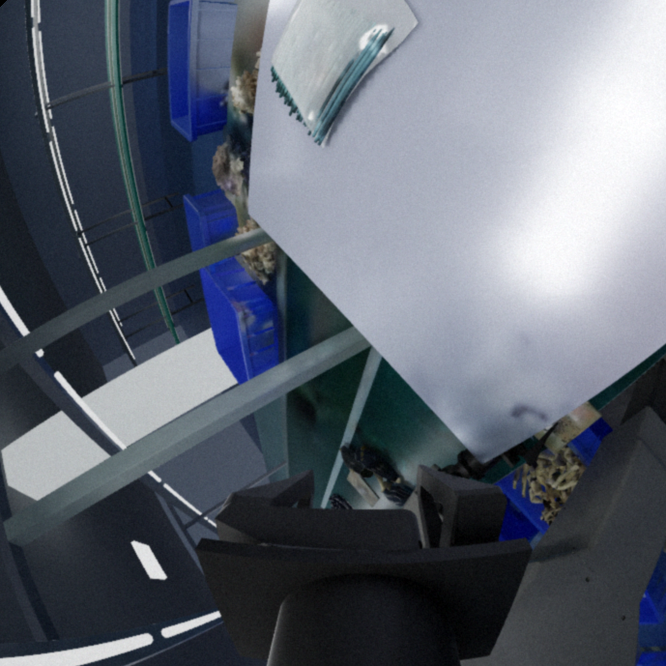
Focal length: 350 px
how far to strafe and how far to raise or lower to aim at the point at column 346, row 292
0.014 metres to the left, 0.101 metres up

Left or right: which way must the jaws travel to line up with the point at column 271, row 167?
Left

In the end effector's frame, what displacement reaches the point at column 547, row 654?
0.222 metres to the right, 0.306 metres down, 0.025 metres forward

